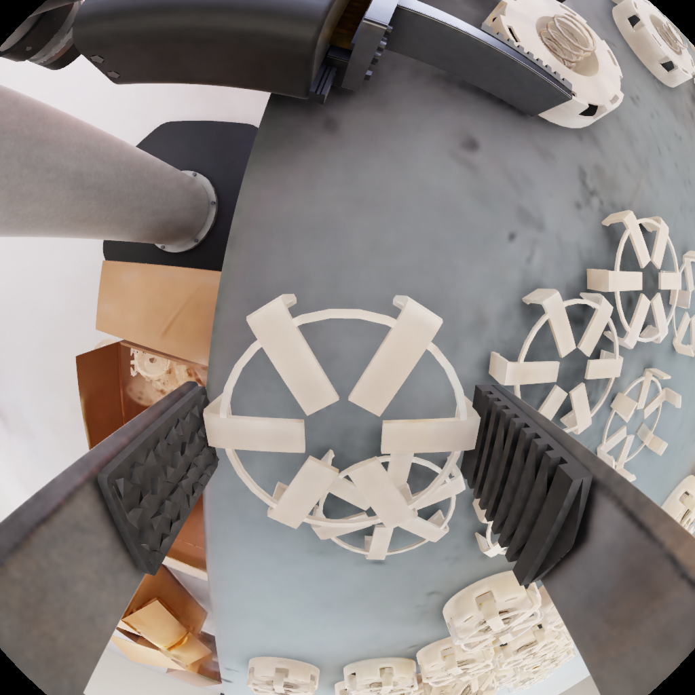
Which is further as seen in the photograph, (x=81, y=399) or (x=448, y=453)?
(x=81, y=399)

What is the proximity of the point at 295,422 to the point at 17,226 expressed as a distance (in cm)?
42.8

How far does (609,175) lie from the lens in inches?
3.64

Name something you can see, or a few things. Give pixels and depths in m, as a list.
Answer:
- cream star insert [295,354]: 0.061 m

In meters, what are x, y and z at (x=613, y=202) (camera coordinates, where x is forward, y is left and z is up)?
(0.096, -0.119, 0.065)

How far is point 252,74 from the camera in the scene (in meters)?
0.06

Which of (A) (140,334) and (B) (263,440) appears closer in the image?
(B) (263,440)

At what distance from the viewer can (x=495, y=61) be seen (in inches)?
2.47

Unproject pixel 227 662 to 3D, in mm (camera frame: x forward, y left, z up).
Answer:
(185, 120, -313)

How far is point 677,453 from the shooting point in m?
0.13

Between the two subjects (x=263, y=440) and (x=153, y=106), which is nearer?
(x=263, y=440)

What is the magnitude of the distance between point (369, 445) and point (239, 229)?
9.3cm

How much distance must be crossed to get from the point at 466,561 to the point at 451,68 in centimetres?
22.7

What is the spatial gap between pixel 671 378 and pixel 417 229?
17.9 centimetres

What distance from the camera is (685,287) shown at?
0.341ft

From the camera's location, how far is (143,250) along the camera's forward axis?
2.267ft

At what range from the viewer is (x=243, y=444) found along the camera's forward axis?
0.07 m

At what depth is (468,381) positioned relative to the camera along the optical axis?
4.48 inches
